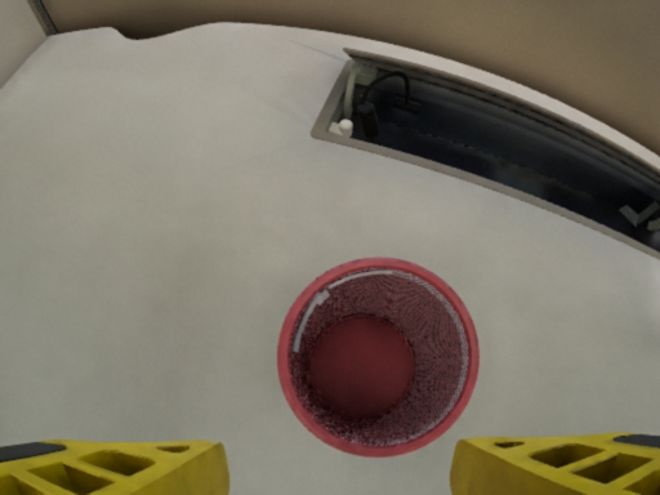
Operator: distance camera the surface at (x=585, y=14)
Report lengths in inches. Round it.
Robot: about 10 inches
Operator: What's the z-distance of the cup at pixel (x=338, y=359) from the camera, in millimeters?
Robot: about 232 millimeters
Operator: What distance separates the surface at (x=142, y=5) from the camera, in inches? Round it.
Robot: about 16 inches
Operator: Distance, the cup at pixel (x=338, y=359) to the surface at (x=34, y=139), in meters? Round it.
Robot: about 0.49 meters
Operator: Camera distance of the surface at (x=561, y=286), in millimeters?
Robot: about 253 millimeters
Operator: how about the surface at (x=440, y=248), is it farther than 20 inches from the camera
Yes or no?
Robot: no
